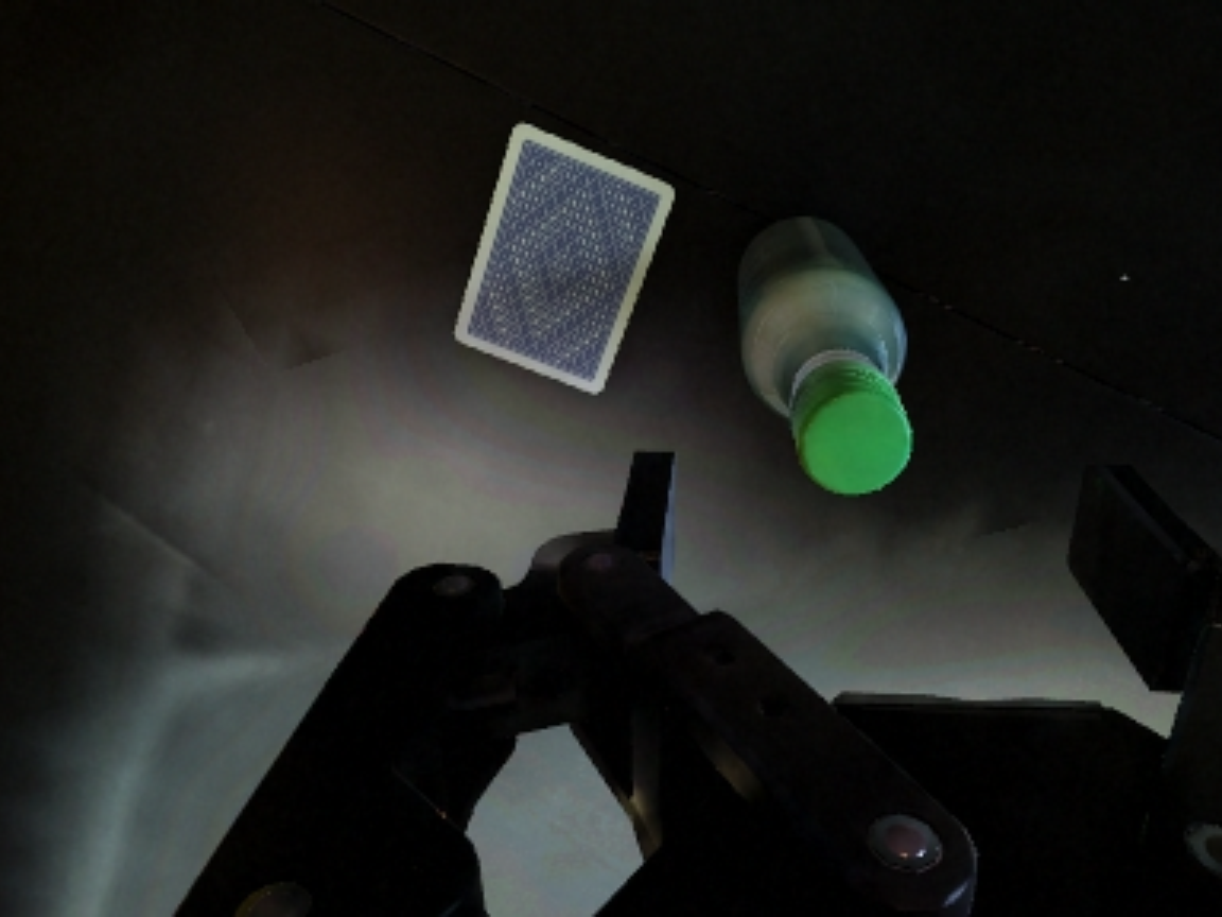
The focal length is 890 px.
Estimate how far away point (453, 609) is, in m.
0.11
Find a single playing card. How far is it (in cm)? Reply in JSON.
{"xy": [590, 237], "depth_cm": 34.0}
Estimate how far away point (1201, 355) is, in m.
0.35
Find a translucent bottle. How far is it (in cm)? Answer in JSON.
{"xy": [813, 304], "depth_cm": 24.0}
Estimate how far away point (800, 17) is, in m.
0.31
